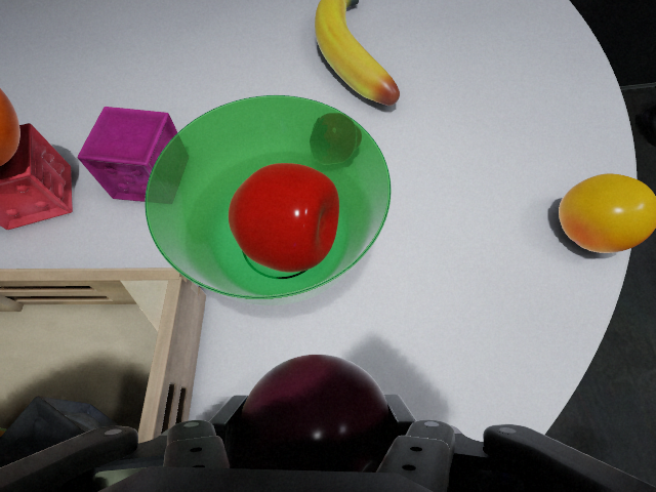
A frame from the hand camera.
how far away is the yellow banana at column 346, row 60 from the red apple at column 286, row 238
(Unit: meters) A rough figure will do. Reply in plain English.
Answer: As the crow flies, the red apple at column 286, row 238 to the yellow banana at column 346, row 60 is 0.22 m.
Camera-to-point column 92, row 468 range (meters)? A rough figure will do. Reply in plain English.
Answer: The camera's distance to point column 92, row 468 comes out to 0.09 m.
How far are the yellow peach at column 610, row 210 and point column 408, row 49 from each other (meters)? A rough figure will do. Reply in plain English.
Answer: distance from the yellow peach at column 610, row 210 to point column 408, row 49 is roughly 0.27 m
